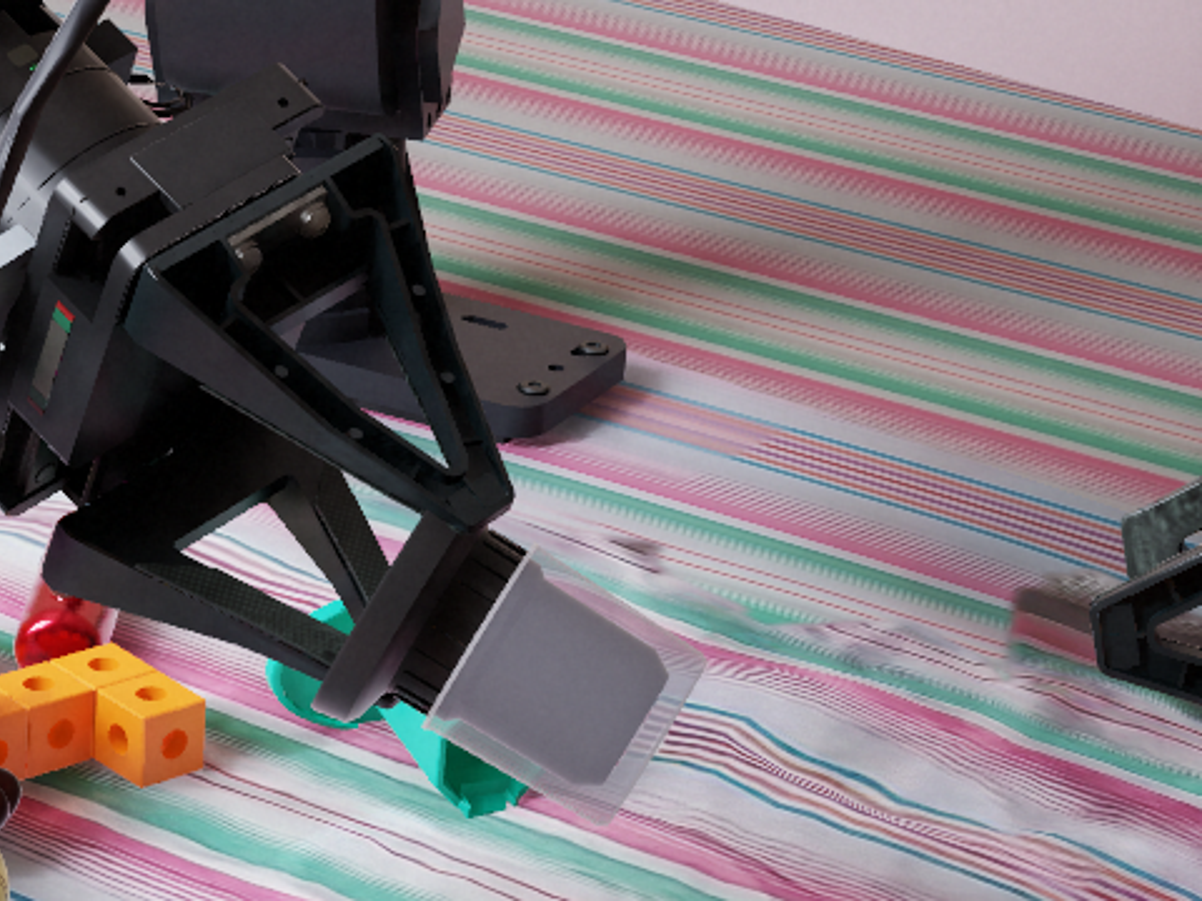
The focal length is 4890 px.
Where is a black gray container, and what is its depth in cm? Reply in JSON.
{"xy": [567, 671], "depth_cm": 97.1}
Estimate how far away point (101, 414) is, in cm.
100.2
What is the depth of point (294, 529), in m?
1.051
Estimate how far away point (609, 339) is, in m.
1.482
